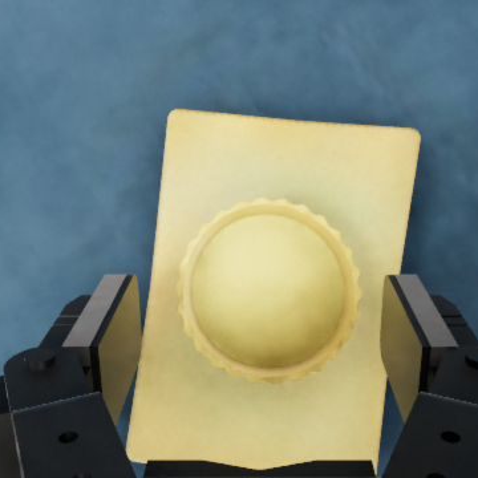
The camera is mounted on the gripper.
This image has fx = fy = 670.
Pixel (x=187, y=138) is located 58 millimeters from the end effector's fingertips.
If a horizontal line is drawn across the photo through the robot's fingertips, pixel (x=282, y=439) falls below it.
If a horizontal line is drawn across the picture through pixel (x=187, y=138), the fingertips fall below it.
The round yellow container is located 25 millimeters from the end effector's fingertips.
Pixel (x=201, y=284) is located 30 millimeters from the end effector's fingertips.
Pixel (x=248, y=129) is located 57 millimeters from the end effector's fingertips.
